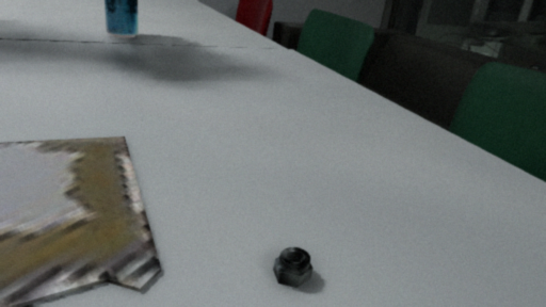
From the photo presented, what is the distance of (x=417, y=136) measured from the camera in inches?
20.73

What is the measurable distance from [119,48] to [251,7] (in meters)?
1.460

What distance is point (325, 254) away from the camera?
0.289m

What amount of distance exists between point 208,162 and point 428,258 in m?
0.210

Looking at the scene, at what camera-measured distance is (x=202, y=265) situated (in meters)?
0.263

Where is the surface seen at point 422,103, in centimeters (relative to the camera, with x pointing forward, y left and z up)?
(185.2, -67.3, 22.3)

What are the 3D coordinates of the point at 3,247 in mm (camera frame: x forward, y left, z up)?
(253, 165, -58)

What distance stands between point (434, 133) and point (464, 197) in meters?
0.173

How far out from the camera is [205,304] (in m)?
0.235

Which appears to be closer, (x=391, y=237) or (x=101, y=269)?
(x=101, y=269)

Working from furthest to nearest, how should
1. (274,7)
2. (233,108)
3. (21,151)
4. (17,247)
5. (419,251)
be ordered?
(274,7) → (233,108) → (21,151) → (419,251) → (17,247)

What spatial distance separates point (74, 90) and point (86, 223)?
1.035 feet

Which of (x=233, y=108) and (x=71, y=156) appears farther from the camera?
(x=233, y=108)

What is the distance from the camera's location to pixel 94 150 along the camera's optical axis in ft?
1.256

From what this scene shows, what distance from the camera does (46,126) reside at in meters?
0.427

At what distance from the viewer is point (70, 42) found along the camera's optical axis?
2.568ft

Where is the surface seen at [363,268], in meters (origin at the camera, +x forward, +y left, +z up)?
(0.280, -0.061, -0.078)

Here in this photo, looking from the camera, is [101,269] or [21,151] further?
[21,151]

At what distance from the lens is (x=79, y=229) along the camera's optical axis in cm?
27.7

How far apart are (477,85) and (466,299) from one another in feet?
2.698

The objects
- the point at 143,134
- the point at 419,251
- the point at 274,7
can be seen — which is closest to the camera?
the point at 419,251

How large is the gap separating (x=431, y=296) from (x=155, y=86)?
1.524ft

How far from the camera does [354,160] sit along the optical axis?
43.8cm
